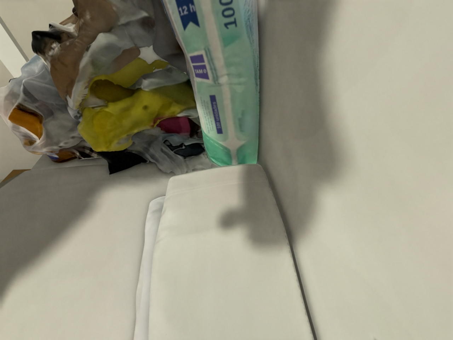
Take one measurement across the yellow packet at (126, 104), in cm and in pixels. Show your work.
Actual size ≈ 22.0 cm
Edge pixels: (77, 126), (188, 77)
Size in the image = sqrt((188 - 77)^2 + (126 - 77)^2) = 121 px
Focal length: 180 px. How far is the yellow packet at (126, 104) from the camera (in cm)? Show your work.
Distance from the camera = focal length * actual size / size in the image = 180 * 22.0 / 121 = 32.7 cm
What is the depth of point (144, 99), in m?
0.323
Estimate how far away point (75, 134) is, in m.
0.373
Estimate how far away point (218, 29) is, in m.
0.213
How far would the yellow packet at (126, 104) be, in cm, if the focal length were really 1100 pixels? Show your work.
Distance from the camera = focal length * actual size / size in the image = 1100 * 22.0 / 121 = 200.0 cm
